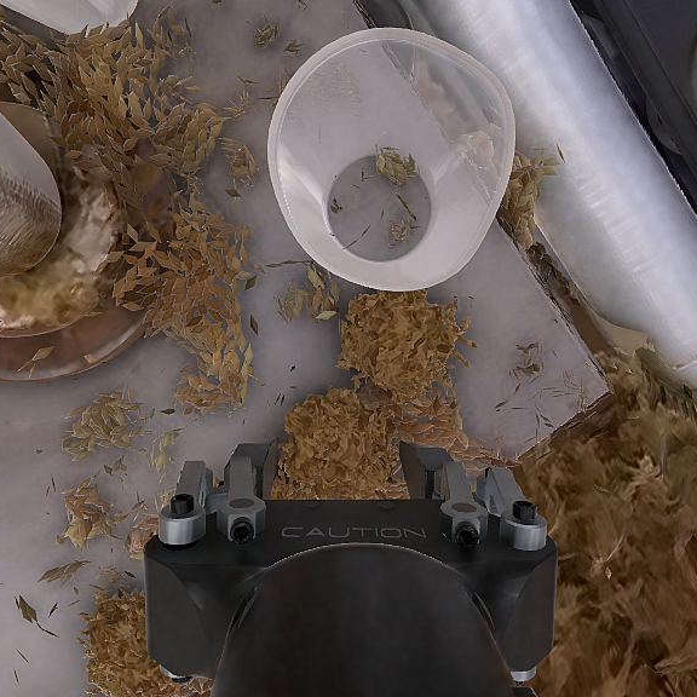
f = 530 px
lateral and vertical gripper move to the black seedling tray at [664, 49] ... 15.5 cm to the right, 18.2 cm up
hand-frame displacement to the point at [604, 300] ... 15.4 cm to the right, 6.3 cm up, 6.9 cm forward
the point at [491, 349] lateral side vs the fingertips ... Right
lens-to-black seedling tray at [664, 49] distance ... 24.9 cm
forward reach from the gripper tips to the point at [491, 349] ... 1.0 cm
